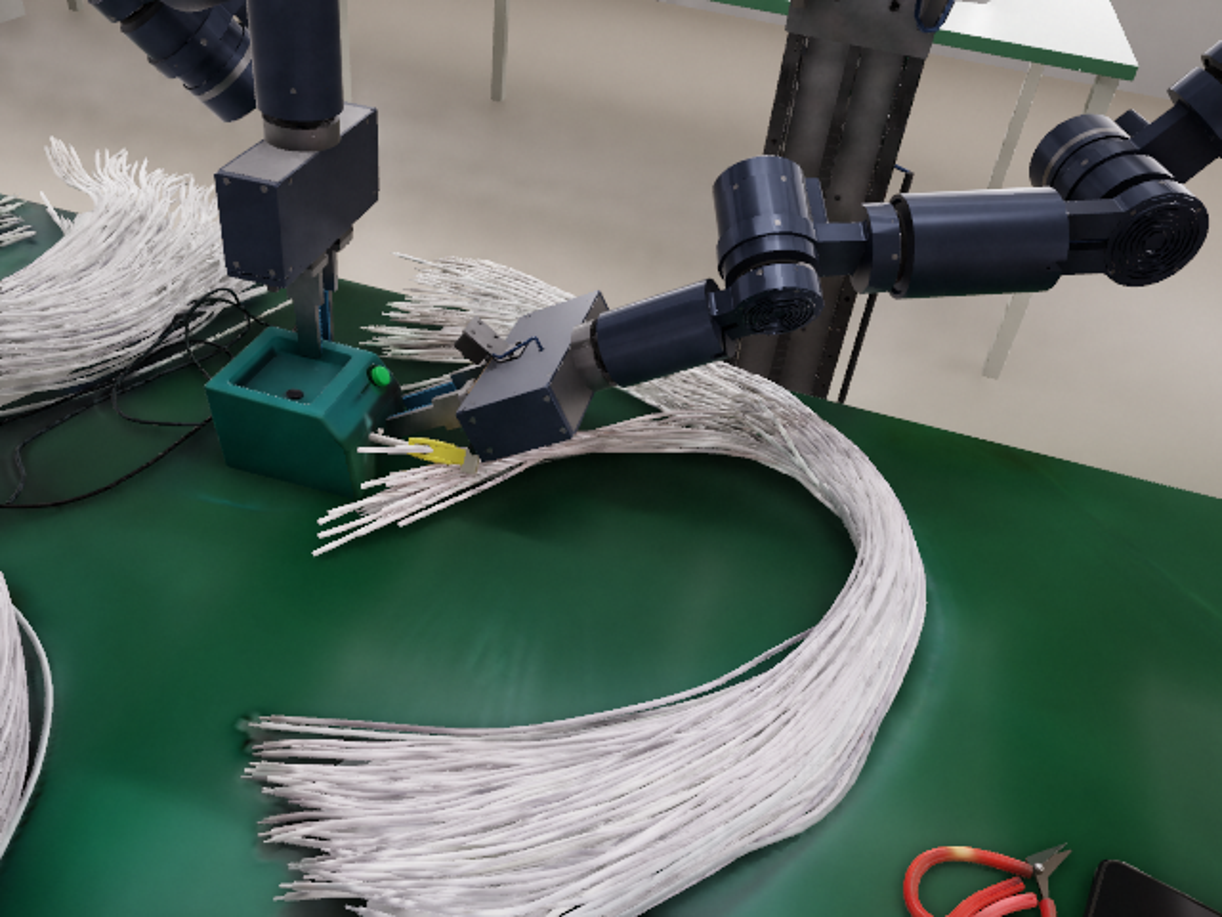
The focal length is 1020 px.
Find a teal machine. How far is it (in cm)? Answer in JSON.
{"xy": [338, 400], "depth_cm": 75.0}
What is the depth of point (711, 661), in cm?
67.8
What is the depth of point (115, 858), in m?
0.529
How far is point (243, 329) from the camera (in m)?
0.931
